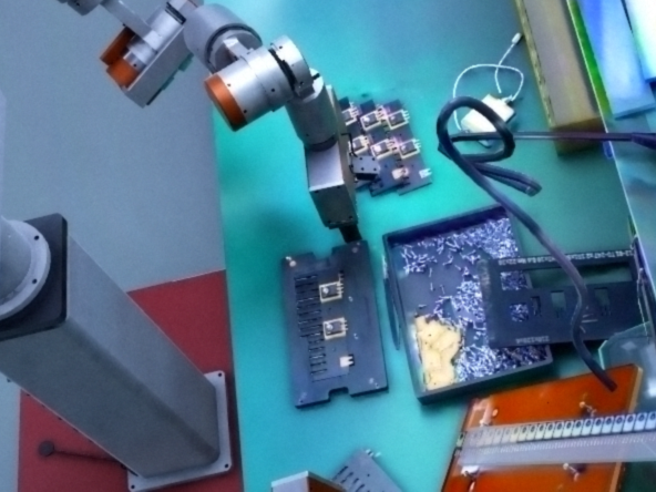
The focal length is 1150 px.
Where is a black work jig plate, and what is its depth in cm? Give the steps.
Pixel: (358, 317)
Edges: (287, 330), (378, 318)
Apparent size = √((378 - 287)² + (330 - 318)²) = 92 px
Actual size ≈ 12.2 cm
Depth = focal length · actual size / apparent size = 1150 · 12.2 / 92 = 152.5 cm
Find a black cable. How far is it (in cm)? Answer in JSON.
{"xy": [531, 185], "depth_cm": 105.3}
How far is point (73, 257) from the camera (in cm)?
147.1
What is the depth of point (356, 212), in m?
1.39
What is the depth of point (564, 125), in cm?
149.6
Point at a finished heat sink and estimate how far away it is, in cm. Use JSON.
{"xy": [385, 152], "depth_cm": 160.7}
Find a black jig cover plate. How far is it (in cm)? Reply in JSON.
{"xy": [518, 336], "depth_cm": 138.8}
